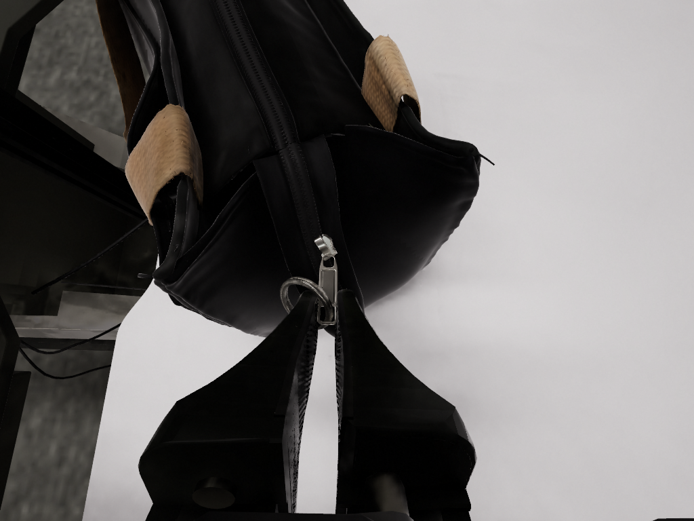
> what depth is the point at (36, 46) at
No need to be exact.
118 cm
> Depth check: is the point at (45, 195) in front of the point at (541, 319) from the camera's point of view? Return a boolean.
false
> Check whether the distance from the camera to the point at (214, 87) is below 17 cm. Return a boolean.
true
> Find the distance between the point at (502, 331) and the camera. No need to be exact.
27 cm
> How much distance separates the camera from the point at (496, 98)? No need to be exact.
32 cm
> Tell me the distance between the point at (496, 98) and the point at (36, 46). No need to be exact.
175 cm
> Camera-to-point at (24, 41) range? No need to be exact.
37 cm
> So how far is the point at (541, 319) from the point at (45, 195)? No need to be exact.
81 cm
